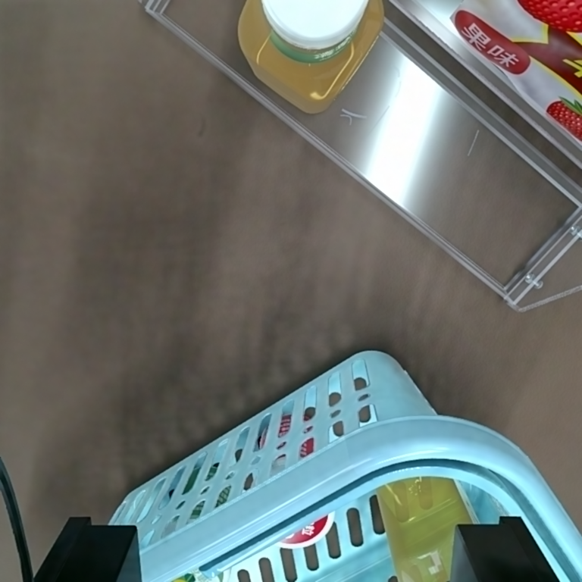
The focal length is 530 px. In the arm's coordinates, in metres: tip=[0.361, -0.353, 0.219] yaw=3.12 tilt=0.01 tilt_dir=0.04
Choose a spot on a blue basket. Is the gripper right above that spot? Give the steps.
Blue basket: at (242, 522)
Going straight down, the gripper lands at: (296, 268)
Gap right in the image ≈ -0.022 m
Gap up in the image ≈ -0.065 m
Image right, in the arm's axes = (cos(yaw), sin(yaw)) = (cos(3.12), sin(3.12)) = (-1.000, 0.022)
Image up, in the arm's axes = (-sin(yaw), cos(yaw)) = (-0.022, -1.000)
Move = gap right × image right + gap up × image up = -0.022 × (-1.000, 0.022) + (-0.065) × (-0.022, -1.000) = (0.023, 0.065) m
Goal = tip + move = (0.361, -0.353) + (0.023, 0.065) = (0.384, -0.288) m
Length of the move = √(0.023² + 0.065²) = 0.069 m
Lined up (within 0.02 m)? 0.069 ≥ 0.02, so no
